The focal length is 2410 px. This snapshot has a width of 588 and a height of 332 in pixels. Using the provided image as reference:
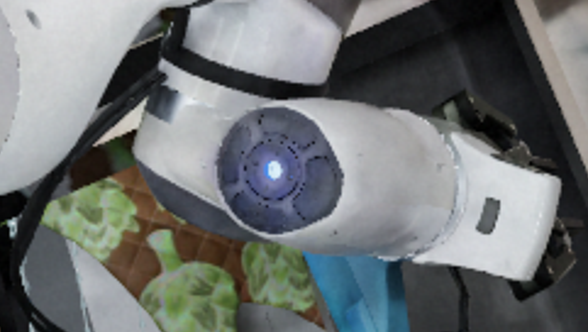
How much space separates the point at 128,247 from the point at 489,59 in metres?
0.307

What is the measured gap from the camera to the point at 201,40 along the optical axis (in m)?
1.359

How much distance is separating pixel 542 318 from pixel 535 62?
18.6 centimetres

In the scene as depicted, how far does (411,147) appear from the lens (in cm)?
134.5

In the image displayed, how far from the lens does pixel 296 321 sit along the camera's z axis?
1870mm

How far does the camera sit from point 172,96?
4.497 feet

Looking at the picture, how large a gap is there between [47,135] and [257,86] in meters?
0.197

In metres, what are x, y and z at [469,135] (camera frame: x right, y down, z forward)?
(0.103, -0.018, 1.416)

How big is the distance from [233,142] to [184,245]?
530 mm

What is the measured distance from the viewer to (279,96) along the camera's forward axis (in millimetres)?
1358

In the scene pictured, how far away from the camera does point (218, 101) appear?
135.5 centimetres

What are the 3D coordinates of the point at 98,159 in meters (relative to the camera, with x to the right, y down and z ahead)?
(-0.138, -0.004, 1.701)

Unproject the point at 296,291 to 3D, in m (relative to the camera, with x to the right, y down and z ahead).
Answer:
(0.002, 0.095, 1.820)

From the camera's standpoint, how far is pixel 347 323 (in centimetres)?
147.3

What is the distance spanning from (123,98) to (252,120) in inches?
4.15

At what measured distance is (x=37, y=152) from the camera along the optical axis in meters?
1.187

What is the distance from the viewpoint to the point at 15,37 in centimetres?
116.2
